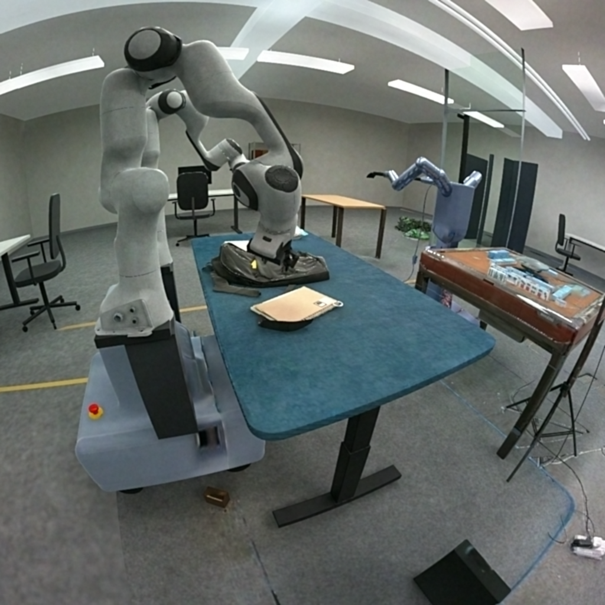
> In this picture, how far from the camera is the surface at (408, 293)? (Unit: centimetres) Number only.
99.6
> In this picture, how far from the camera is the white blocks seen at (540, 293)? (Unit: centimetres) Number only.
106.9
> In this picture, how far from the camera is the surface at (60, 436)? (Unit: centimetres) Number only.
110.6
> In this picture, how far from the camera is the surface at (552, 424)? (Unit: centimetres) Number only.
128.4
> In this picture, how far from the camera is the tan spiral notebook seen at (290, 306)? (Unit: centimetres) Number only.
84.6
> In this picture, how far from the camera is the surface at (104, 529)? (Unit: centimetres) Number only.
75.6
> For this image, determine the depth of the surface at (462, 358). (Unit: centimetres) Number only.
65.0
